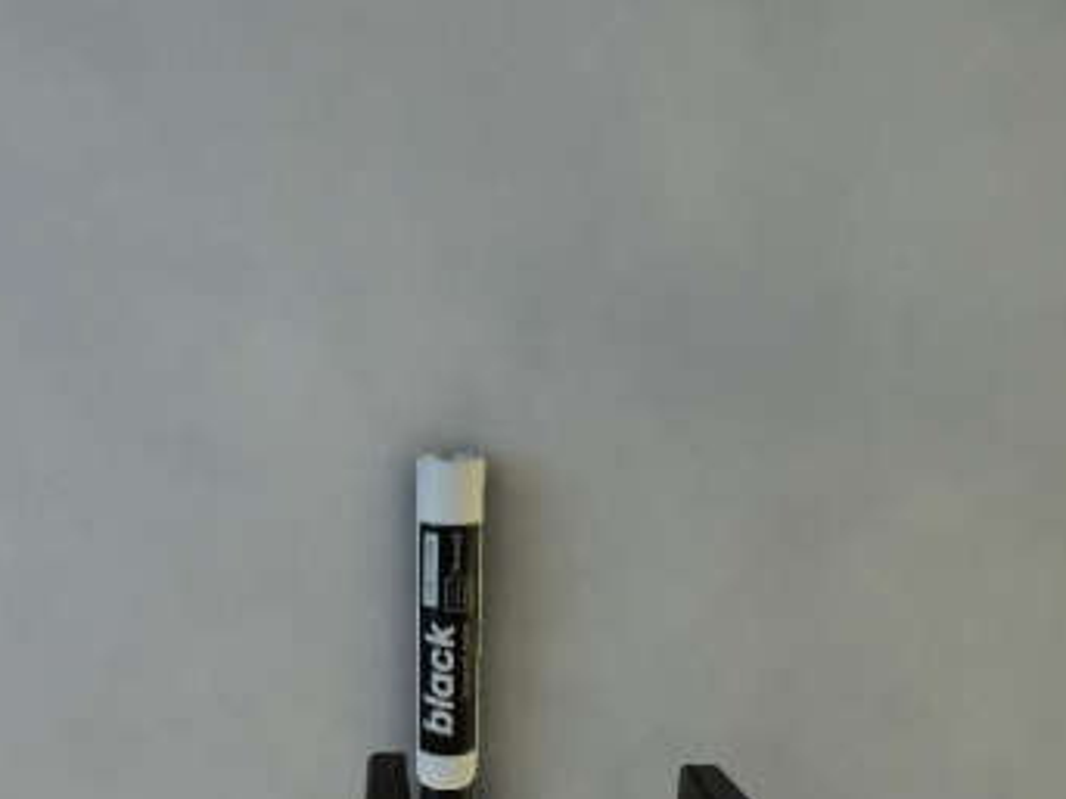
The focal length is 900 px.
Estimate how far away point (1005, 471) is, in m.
0.278
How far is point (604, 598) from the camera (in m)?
0.268
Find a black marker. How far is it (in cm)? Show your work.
Location: (458, 682)
Opposite edges: (450, 454), (450, 789)
Span in pixels = 789 - 454 = 335 px
Real span ≈ 9.2 cm
Depth = focal length * real span / span in pixels = 900 * 9.2 / 335 = 24.7 cm
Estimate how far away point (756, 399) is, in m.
0.270
